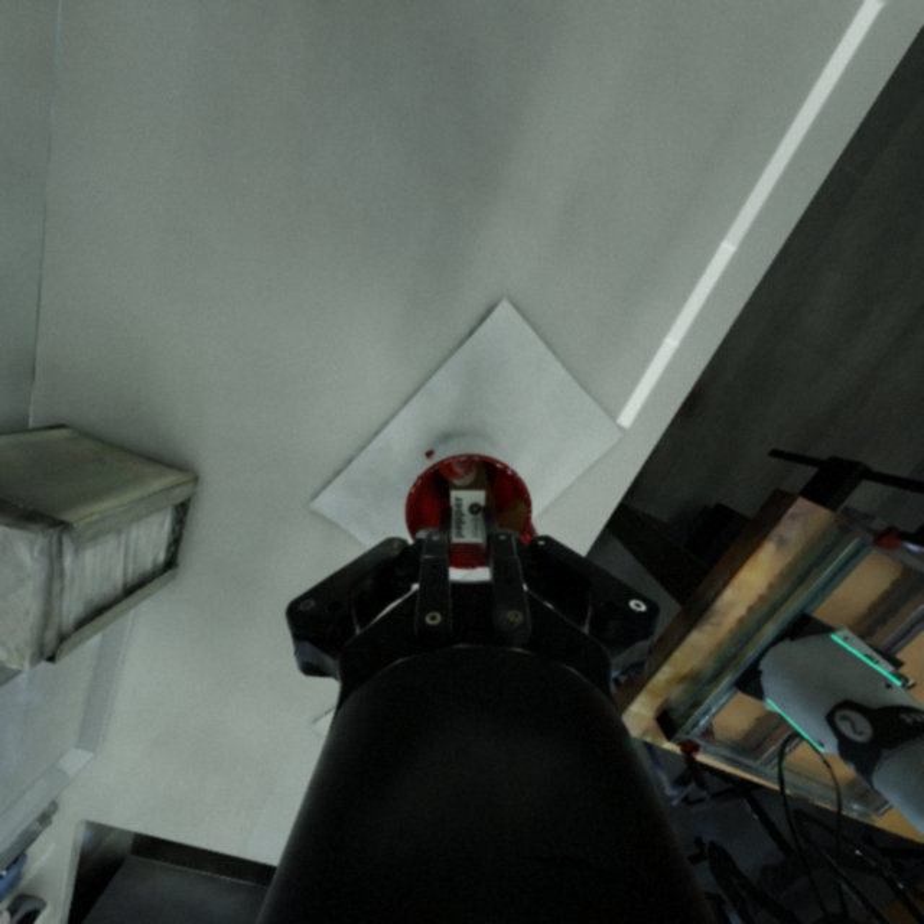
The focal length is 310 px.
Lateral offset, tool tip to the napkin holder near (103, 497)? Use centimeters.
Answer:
left: 29.8
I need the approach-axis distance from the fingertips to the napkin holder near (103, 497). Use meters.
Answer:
0.052
